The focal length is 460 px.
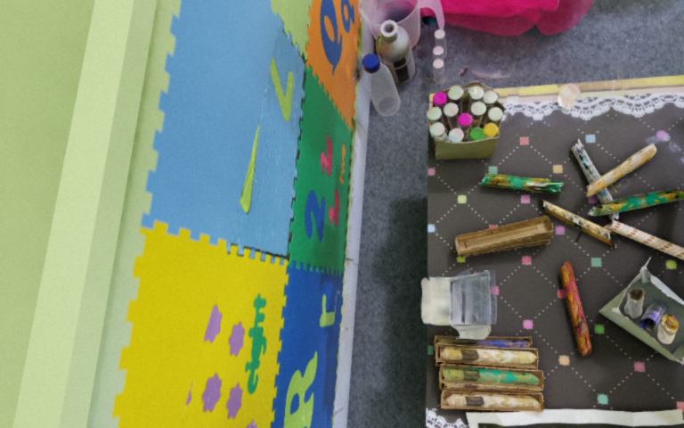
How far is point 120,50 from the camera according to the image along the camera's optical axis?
319mm

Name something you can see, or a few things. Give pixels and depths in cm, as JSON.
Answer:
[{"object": "silver bottle", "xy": [399, 58], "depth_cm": 96.7}, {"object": "cream roll", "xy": [456, 401], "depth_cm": 67.8}, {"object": "green cylinder", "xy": [499, 377], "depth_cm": 65.7}]

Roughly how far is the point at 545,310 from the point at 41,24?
0.691 meters

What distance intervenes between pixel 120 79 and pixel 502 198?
59.4cm

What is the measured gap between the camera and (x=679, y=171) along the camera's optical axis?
0.683 metres

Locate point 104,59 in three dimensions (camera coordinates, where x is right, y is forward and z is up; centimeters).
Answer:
(-16.5, 32.1, 10.8)

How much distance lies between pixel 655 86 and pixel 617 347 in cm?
40.2

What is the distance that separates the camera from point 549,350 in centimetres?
68.1

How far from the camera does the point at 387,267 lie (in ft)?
3.345

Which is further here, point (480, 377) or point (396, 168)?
point (396, 168)

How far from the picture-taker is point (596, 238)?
694 mm

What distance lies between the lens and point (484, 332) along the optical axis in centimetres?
62.5

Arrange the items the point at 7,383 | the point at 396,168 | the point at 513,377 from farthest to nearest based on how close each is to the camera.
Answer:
the point at 396,168 > the point at 513,377 > the point at 7,383

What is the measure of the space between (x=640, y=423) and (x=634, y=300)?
0.577 ft

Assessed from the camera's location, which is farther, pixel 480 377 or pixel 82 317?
pixel 480 377

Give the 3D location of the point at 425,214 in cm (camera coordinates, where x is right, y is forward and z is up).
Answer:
(18.4, 102.0, -0.1)

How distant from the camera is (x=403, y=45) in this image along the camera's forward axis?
0.947 meters

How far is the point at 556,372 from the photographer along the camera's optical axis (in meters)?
0.673
